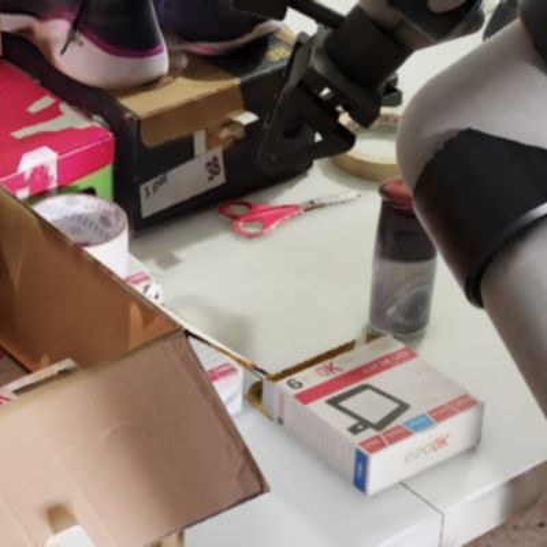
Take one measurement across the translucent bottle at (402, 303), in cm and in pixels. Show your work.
Actual size ≈ 4.7 cm
Edge pixels: (369, 302), (431, 304)
Apparent size = √((431 − 369)² + (304 − 302)²) = 62 px
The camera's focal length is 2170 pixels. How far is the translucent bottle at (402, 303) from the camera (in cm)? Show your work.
Distance from the camera = focal length × actual size / apparent size = 2170 × 4.7 / 62 = 164.5 cm
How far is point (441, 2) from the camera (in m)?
1.541
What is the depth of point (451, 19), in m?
1.551
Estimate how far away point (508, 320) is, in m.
1.006
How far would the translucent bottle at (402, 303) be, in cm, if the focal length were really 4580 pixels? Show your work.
Distance from the camera = focal length × actual size / apparent size = 4580 × 4.7 / 62 = 347.2 cm
